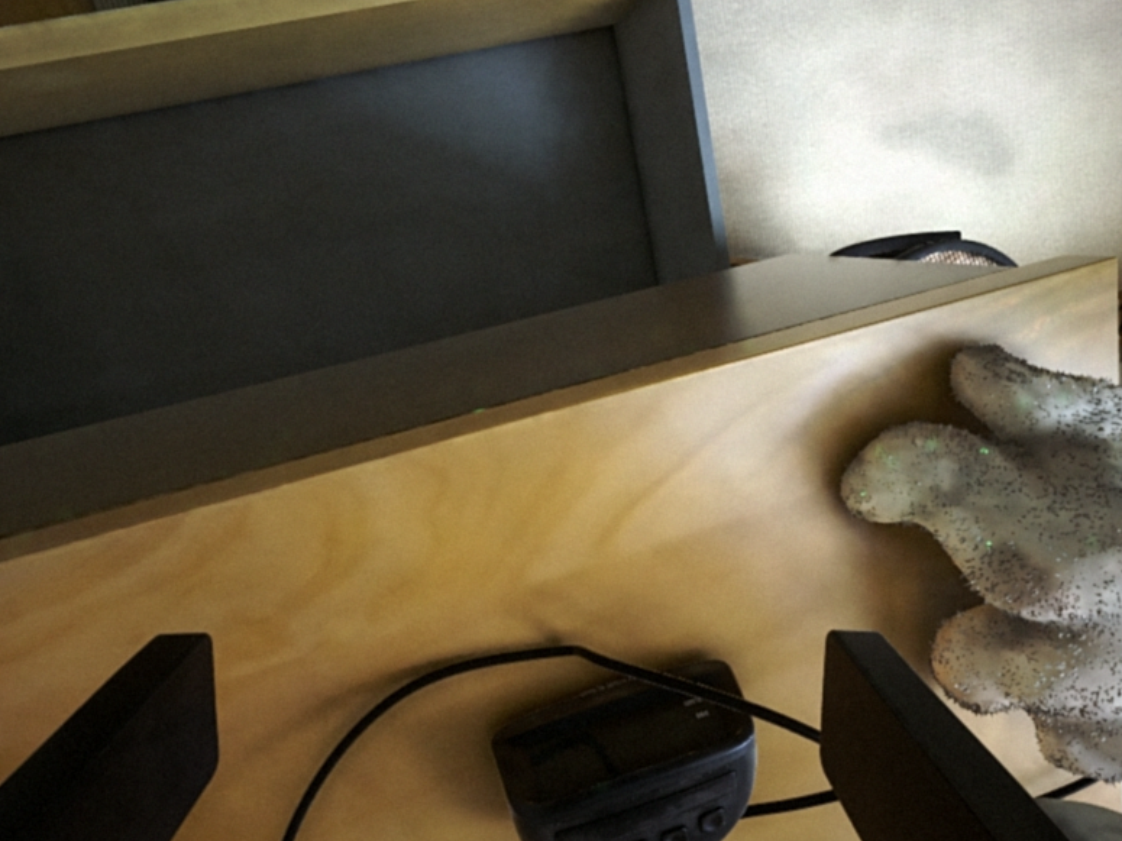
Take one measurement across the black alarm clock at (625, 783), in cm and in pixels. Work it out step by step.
Real size ≈ 9.2 cm
Edge pixels: (512, 821), (755, 740)
Apparent size = √((755 − 512)² + (821 − 740)²) = 256 px
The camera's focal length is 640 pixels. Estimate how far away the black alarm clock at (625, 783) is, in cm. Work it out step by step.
Depth = focal length × real size ÷ apparent size = 640 × 9.2 ÷ 256 = 23.0 cm
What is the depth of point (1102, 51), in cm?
111.4
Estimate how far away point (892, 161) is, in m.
1.07
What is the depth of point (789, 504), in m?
0.27
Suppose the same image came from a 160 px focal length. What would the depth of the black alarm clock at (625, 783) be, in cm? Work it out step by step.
Depth = focal length × real size ÷ apparent size = 160 × 9.2 ÷ 256 = 5.8 cm
